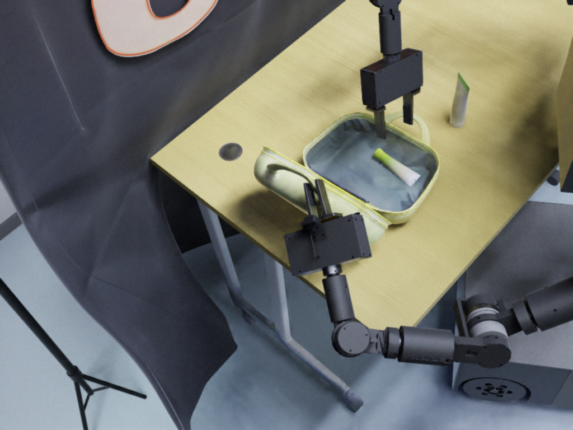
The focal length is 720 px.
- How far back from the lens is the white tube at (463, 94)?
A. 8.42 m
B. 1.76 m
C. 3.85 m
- B
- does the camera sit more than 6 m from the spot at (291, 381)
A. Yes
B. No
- B
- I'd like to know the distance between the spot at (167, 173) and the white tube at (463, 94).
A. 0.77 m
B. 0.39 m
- A
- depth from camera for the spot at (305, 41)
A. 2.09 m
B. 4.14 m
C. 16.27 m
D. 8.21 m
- A
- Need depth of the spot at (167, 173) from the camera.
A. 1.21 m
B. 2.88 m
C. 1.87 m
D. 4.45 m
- C
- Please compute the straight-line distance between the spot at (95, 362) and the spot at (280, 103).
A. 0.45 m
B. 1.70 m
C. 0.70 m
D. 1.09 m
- D
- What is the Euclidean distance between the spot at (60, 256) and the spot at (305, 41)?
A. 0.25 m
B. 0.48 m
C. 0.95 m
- C
